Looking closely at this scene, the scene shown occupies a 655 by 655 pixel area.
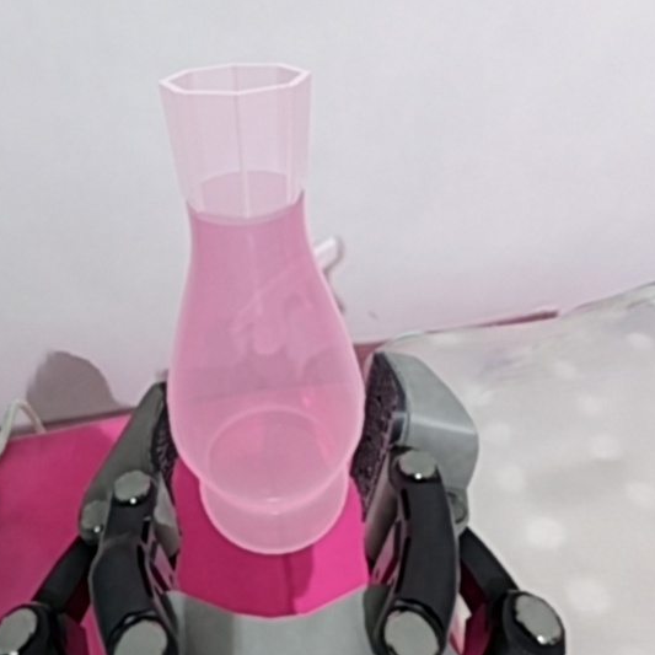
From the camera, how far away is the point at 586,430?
0.198m

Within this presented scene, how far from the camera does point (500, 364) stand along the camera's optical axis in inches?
9.08

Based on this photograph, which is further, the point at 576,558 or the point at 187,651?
the point at 576,558

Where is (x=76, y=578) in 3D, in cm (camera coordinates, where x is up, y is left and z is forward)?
(-5.7, 5.6, 6.3)

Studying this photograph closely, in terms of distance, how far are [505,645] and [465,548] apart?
0.020m

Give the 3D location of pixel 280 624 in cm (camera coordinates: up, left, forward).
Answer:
(-5.3, 0.9, 5.5)

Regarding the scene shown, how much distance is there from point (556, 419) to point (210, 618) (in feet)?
0.642

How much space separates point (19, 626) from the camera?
50 millimetres

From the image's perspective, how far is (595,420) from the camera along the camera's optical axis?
20.4cm

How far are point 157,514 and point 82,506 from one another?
0.019 meters

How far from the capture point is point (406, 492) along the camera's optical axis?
0.076 meters

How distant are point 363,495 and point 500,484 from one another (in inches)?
3.09

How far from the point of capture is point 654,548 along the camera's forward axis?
163 mm

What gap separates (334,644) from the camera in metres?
0.054

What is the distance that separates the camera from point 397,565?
0.066 metres
